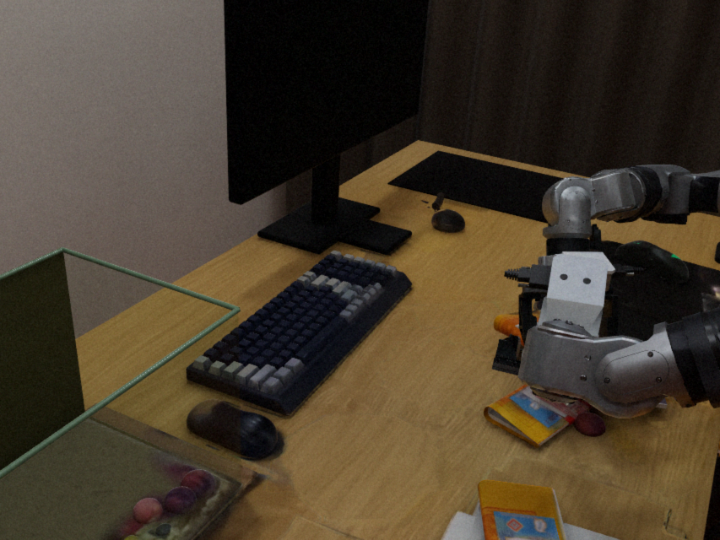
How far is the keyboard at <319, 323> located from the computer monitor at <298, 73>?
Answer:
0.37 m.
Depth to the surface at <279, 445>, please.
Answer:
0.86 m.
How far from the camera would you say the keyboard at <319, 323> is?
Answer:
1.05 m.
